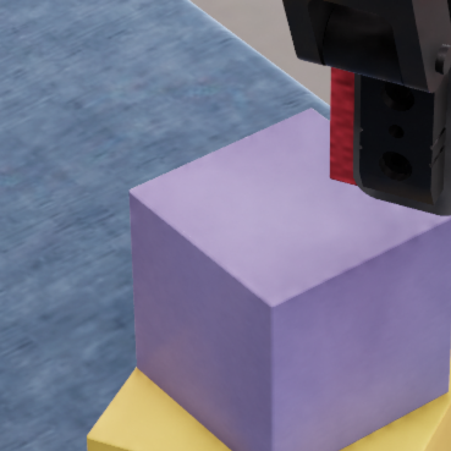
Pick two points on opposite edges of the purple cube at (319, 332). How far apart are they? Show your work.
Real size ≈ 6.9 cm
Edges: (221, 149), (373, 432)
Apparent size = √((373 - 221)² + (432 - 149)²) = 321 px
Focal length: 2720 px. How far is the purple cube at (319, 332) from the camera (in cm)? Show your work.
Distance = focal length × real size / apparent size = 2720 × 6.9 / 321 = 58.5 cm
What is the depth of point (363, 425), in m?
0.588
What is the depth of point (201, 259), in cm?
56.3
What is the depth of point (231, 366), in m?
0.570
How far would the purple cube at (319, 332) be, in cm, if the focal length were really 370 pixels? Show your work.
Distance = focal length × real size / apparent size = 370 × 6.9 / 321 = 8.0 cm
